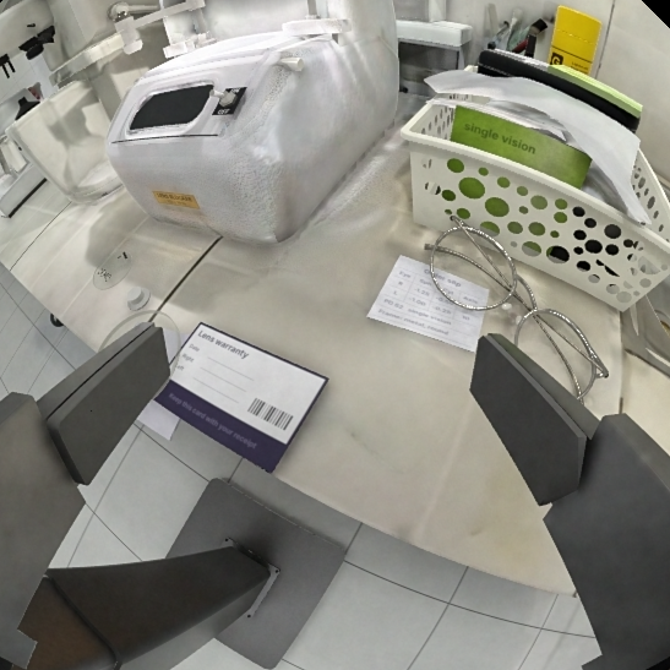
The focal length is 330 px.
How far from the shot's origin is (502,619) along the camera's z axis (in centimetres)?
65.6

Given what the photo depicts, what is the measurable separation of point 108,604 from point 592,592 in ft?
1.564

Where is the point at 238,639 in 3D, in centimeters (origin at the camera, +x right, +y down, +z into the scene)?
(-28.1, 90.8, 64.3)

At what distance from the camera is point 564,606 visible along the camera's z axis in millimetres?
632

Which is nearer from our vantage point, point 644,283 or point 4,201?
point 644,283

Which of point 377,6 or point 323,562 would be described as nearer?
point 377,6

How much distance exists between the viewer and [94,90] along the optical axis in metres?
0.236

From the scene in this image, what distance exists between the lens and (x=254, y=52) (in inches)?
5.61

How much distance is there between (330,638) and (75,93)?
1.308m

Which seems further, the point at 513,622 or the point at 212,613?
the point at 513,622

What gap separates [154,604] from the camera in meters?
0.301

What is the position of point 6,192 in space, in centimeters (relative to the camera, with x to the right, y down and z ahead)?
(-57.6, -26.7, 33.1)

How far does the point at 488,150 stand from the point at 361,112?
0.394 feet

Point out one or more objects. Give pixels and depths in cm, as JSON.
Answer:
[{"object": "white tissue paper", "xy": [598, 132], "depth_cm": 14.4}, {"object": "white prescription slip", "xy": [402, 304], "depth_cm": 19.2}, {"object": "white perforated basket", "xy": [594, 208], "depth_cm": 13.7}]

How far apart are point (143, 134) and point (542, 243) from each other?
0.894ft

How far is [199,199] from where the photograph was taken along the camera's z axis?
193 mm

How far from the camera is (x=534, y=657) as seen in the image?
1.805 feet

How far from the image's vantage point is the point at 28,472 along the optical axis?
0.030 meters
